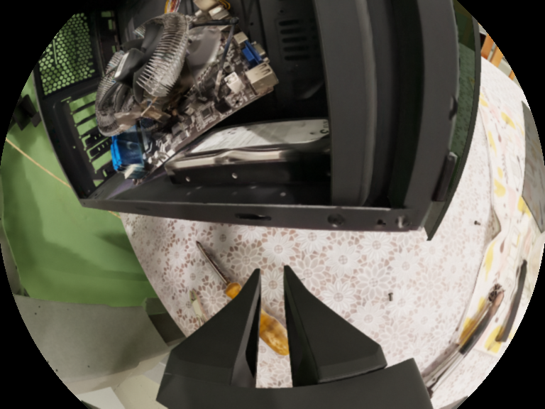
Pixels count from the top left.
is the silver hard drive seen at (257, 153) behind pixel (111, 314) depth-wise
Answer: no
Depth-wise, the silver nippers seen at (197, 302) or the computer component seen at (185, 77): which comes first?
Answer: computer component
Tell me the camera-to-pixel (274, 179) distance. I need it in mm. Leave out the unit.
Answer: 123
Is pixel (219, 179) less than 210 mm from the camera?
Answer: yes
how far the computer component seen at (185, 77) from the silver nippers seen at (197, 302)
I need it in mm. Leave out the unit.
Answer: 245
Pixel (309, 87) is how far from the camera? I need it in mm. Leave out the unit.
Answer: 201
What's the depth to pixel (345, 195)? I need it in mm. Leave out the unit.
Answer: 89
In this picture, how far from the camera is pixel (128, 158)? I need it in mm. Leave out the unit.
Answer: 140
